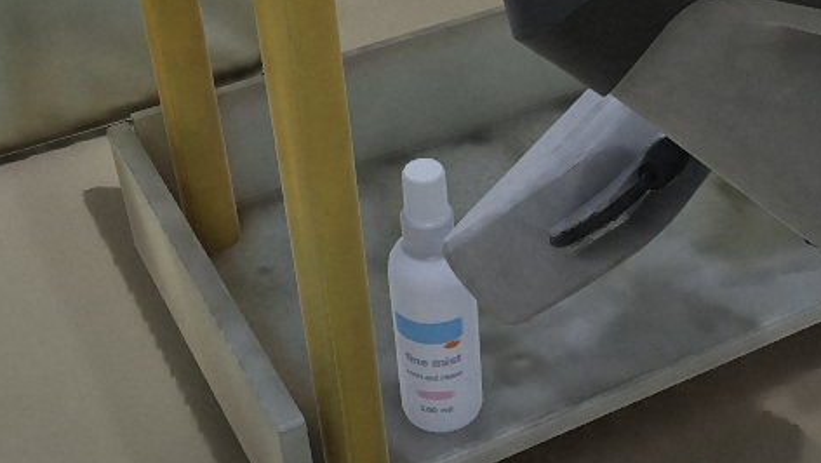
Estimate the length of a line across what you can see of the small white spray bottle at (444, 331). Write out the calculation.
Real size ≈ 3.6 cm
Edge pixels: (394, 337), (478, 328)
Apparent size = √((478 − 394)² + (337 − 328)²) = 84 px
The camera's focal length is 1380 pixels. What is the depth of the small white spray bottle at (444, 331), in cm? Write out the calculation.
Depth = focal length × real size / apparent size = 1380 × 3.6 / 84 = 59.1 cm
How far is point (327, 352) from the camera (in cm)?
54.0
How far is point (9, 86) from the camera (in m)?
0.87
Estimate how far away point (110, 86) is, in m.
0.91
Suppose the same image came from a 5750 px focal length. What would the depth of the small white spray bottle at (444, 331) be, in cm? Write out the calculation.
Depth = focal length × real size / apparent size = 5750 × 3.6 / 84 = 246.4 cm
